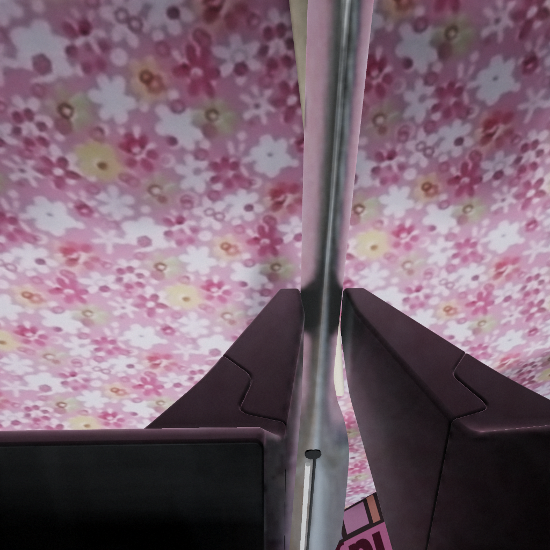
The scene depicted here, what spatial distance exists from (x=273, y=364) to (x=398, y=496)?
0.091 feet

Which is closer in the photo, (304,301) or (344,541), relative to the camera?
(304,301)

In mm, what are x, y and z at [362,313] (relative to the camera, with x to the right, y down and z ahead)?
(15, 7, 94)

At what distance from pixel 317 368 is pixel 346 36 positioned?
2.61 inches

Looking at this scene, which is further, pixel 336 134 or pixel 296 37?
pixel 296 37

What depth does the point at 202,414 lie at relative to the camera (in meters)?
0.062

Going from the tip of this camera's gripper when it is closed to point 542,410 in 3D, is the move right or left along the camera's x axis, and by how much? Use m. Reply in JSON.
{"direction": "right", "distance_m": 0.023}

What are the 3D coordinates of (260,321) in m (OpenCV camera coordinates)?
(-0.002, 0.008, 0.090)

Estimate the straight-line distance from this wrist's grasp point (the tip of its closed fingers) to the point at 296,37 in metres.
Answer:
0.073

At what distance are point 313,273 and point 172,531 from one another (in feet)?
0.210

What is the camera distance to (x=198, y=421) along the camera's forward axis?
0.198 ft

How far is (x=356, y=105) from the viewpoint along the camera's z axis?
0.080m

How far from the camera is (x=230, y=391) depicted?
6.7cm

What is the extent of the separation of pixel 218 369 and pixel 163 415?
0.042ft

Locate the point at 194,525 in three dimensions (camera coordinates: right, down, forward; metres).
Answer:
(-0.006, 0.018, 0.040)

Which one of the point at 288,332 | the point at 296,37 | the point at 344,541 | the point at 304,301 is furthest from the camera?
the point at 344,541

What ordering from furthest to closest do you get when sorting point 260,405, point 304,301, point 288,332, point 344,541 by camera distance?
point 344,541
point 304,301
point 288,332
point 260,405

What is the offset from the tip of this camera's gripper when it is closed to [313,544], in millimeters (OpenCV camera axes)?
(4, 76, 55)

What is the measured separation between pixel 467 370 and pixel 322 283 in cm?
3.4

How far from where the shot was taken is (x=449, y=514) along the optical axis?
0.063 metres

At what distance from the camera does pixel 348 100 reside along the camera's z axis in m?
0.078

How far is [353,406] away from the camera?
0.330 ft

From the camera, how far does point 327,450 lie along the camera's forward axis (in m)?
0.138

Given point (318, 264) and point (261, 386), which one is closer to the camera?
point (261, 386)

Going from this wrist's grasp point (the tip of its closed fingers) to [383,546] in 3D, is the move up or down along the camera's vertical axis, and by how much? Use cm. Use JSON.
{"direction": "down", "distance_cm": 14.5}

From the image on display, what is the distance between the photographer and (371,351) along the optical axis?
0.088 m

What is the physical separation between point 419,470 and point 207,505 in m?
0.041
